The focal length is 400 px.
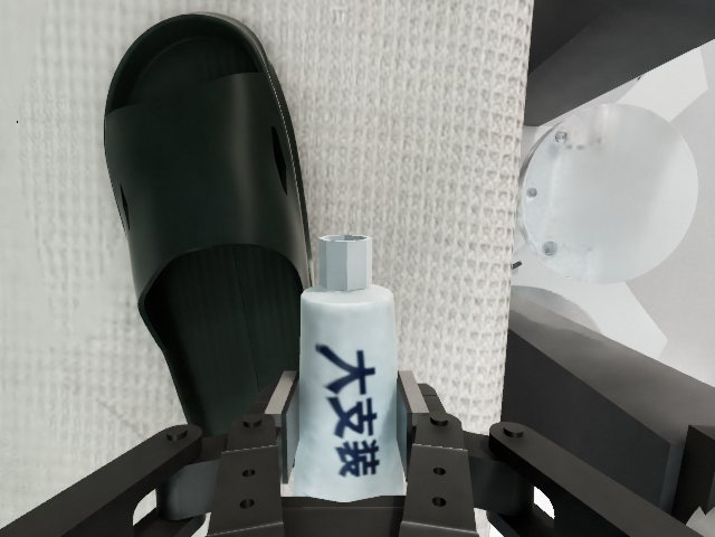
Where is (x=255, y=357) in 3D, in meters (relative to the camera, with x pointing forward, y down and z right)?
(0.255, 0.056, -0.065)

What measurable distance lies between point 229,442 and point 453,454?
0.054 meters

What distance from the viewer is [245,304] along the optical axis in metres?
0.252

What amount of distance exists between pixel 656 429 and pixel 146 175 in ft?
1.246

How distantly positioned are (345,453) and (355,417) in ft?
0.047

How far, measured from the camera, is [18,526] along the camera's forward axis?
0.073 m

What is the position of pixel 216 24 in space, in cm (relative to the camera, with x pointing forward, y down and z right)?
(22.3, -13.5, -7.8)

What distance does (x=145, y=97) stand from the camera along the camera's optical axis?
0.241m

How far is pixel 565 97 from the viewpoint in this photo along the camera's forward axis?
66.1cm

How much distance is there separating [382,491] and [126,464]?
9.0 centimetres

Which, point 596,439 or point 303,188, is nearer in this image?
point 303,188

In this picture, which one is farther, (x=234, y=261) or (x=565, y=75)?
(x=565, y=75)

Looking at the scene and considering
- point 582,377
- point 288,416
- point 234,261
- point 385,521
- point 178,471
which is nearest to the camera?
point 385,521

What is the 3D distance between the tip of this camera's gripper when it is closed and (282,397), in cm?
3.1

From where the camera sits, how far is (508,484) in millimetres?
101

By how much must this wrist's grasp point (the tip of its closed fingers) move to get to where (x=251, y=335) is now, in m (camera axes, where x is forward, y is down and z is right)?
(0.104, -0.008, -0.063)

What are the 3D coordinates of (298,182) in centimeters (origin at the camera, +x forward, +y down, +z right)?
(24.9, -5.3, -3.6)

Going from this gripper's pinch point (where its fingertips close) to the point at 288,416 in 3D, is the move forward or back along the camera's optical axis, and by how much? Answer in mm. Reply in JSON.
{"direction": "back", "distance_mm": 28}

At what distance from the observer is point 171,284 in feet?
0.824

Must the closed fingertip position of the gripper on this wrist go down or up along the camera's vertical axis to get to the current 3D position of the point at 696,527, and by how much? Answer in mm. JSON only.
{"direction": "down", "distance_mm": 117}

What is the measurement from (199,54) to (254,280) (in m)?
0.137

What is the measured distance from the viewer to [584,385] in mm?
381

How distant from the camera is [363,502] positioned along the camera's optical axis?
0.268 feet

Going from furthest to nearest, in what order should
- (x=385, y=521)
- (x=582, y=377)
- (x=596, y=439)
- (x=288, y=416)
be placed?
(x=582, y=377) → (x=596, y=439) → (x=288, y=416) → (x=385, y=521)

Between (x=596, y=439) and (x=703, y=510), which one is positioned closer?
(x=703, y=510)

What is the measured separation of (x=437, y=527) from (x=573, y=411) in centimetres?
40.0

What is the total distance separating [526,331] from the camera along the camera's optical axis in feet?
1.836
